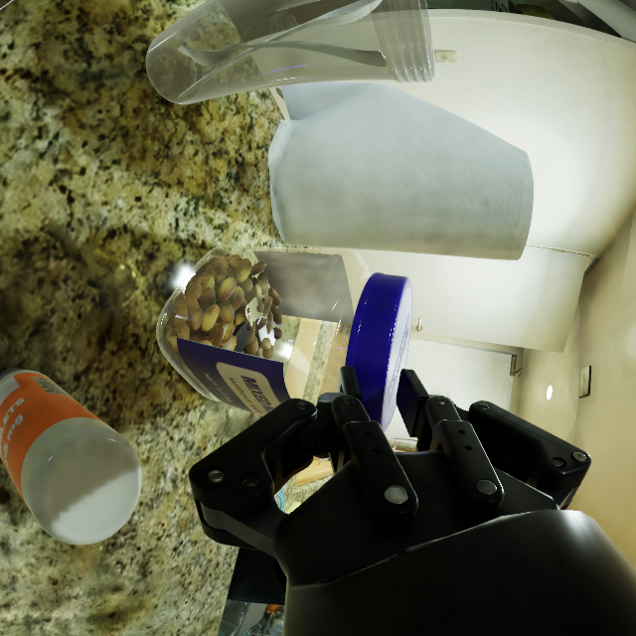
[request] Does the camera see point x=205, y=463 at a greater distance than point x=46, y=232?
[A] Yes [B] No
[reply] [B]
[request] Judge whether point x=253, y=501 lies more than 1in away from the camera.
[A] No [B] Yes
[reply] [B]
[request] Find the distance between point x=205, y=463 and point x=46, y=232.
[A] 13in [B] 60in [C] 6in [D] 28in
[reply] [C]
[request] Depth-wise, point x=69, y=286 or point x=247, y=413: which comes first?
[A] point x=69, y=286 [B] point x=247, y=413
[reply] [A]
[request] I'd like to know the distance between point x=75, y=75 and point x=247, y=413.
[A] 8in [B] 15in
[reply] [B]
[request] Depth of point x=18, y=510 from the viewer?
[A] 2in [B] 4in
[reply] [B]
